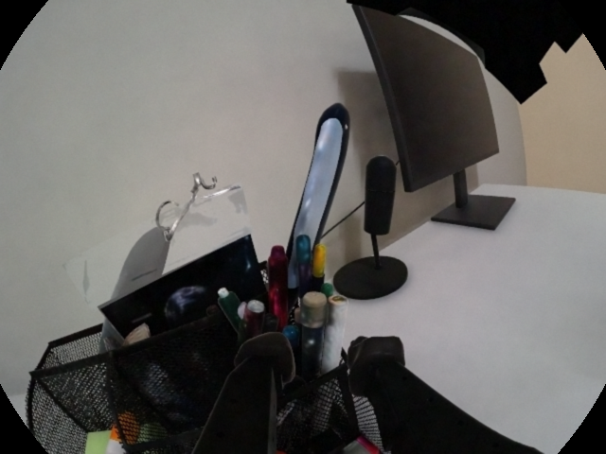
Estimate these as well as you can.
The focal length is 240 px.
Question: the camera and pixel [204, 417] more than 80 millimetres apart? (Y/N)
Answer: Y

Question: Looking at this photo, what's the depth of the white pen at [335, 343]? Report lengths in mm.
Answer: 94 millimetres, roughly.

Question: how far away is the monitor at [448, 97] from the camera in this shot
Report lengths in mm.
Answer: Close to 355 millimetres.

